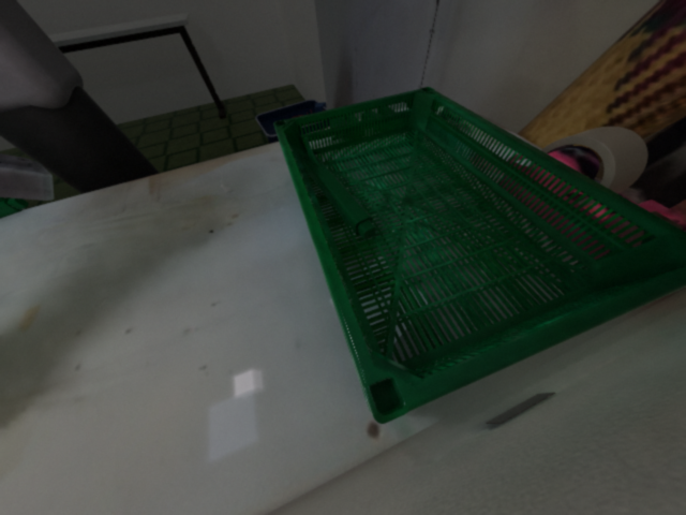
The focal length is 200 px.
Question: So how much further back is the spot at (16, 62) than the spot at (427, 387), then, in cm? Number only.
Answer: 21.1

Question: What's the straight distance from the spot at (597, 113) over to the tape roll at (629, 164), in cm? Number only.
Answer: 18.0

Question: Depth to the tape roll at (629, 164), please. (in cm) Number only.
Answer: 20.8

